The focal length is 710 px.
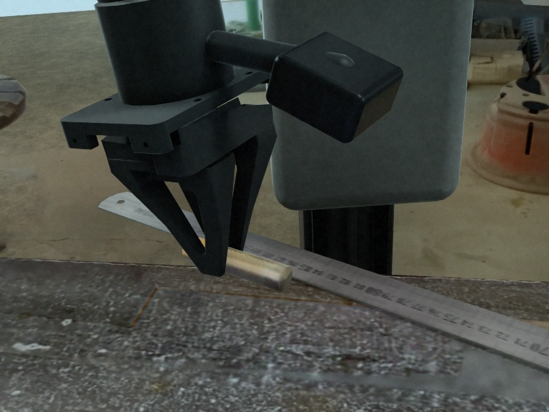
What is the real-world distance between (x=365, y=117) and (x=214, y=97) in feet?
0.243

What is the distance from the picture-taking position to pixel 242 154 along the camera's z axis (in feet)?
1.154

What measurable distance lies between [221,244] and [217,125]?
6.6 cm

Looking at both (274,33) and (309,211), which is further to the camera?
(309,211)

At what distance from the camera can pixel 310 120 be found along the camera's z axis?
283mm

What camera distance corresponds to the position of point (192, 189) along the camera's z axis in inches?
13.00

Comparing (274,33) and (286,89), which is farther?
(274,33)

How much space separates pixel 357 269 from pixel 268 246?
6.5cm

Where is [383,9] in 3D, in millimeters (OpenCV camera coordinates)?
(85, -153, 555)

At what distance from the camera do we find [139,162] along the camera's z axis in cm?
33.7

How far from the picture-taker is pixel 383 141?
0.608 meters

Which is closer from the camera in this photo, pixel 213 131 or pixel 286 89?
pixel 286 89

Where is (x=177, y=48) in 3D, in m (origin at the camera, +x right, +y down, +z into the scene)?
(-0.042, -0.069, 0.309)

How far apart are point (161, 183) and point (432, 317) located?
0.169 meters

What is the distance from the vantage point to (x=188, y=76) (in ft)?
1.031

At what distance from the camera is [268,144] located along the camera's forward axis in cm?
35.4

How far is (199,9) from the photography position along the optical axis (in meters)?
0.309
